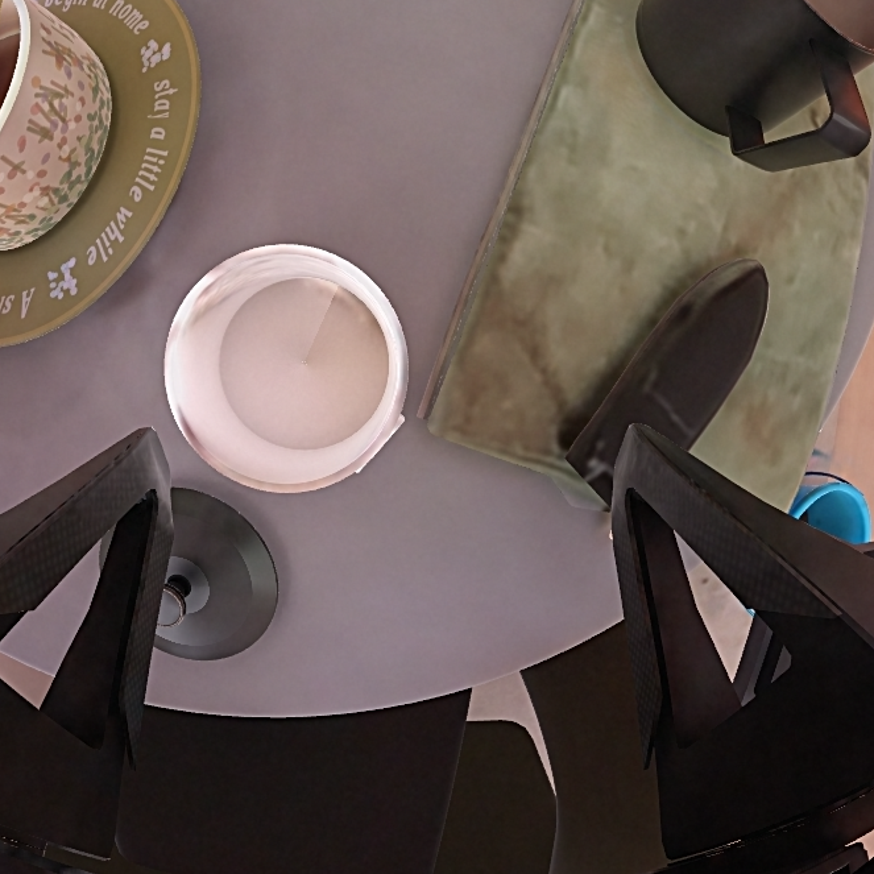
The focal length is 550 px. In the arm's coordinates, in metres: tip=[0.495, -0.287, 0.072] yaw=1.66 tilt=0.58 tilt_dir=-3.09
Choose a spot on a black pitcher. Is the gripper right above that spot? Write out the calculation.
Black pitcher: pixel (767, 23)
Spot straight below the gripper: (384, 425)
Error right in the image ~ 0.120 m
Error up in the image ~ 0.122 m
Image right, in the arm's axes = (cos(yaw), sin(yaw)) = (cos(1.66), sin(1.66)) = (-0.089, 0.996)
Image up, in the arm's axes = (-sin(yaw), cos(yaw)) = (-0.996, -0.089)
Move = error right * image right + error up * image up = 0.120 * (-0.089, 0.996) + 0.122 * (-0.996, -0.089) = (-0.132, 0.109) m
Goal = tip + move = (0.495, -0.287) + (-0.132, 0.109) = (0.363, -0.178) m
Distance to move = sqrt((-0.132)**2 + 0.109**2) = 0.171 m
Lined up (within 0.02 m)? 0.171 >= 0.02, so no
